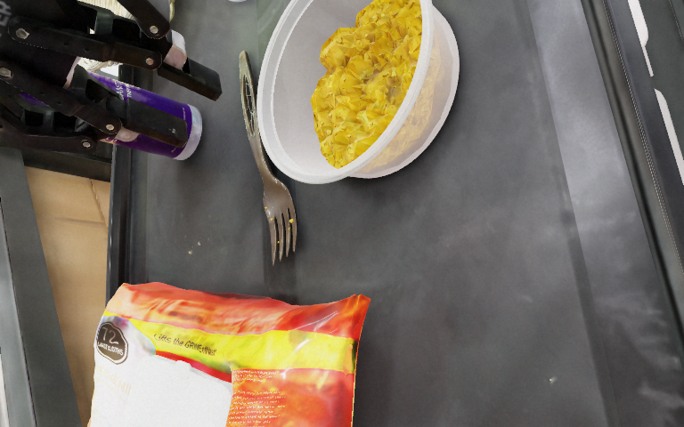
Depth of the fork near (273, 192) from the viewer?
Answer: Roughly 0.336 metres from the viewpoint.
How far is the fork near (273, 192) away from the clear plastic bowl near (400, 143)?
Answer: It's about 0.117 metres.
please estimate depth for the clear plastic bowl near (400, 143)
Answer: Around 0.245 metres.
how far away is point (583, 246) from the camera in this shot
Answer: Somewhere near 0.203 metres.
What's the camera depth reading for point (656, 0)?
Answer: Somewhere near 0.519 metres.
Please report the distance between the lens and point (344, 248).
Answer: Close to 0.292 metres.
Is point (223, 21) more than 0.3 metres from where the picture was taken? (Y/N)
Answer: Y.
Point (292, 361) or point (375, 242): which one is farther away from the camera?
Answer: point (375, 242)
